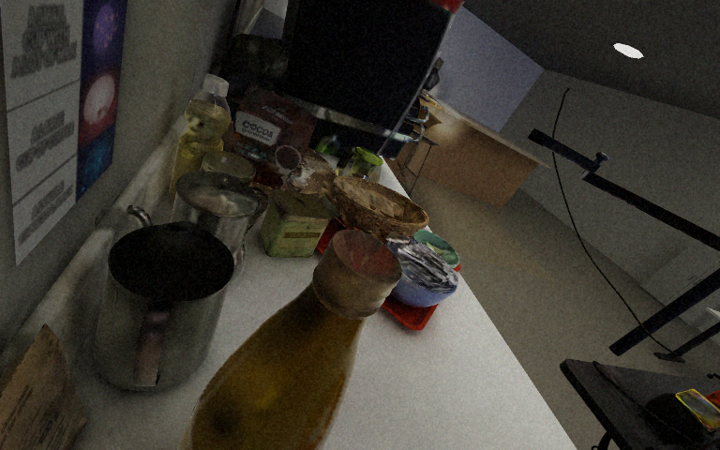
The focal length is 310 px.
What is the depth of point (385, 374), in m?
0.418
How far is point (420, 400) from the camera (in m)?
0.410
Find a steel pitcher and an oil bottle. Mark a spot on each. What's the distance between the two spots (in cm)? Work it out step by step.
Steel pitcher: pixel (179, 327), depth ≈ 24.7 cm
Oil bottle: pixel (203, 125), depth ≈ 43.2 cm
Difference in the image plane ≈ 23.6 cm
Depth difference = 43.2 - 24.7 = 18.5 cm
Straight-line distance = sqrt(difference in the image plane^2 + depth difference^2) = sqrt(23.6^2 + 18.5^2) = 30.0 cm
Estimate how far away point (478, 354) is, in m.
0.544
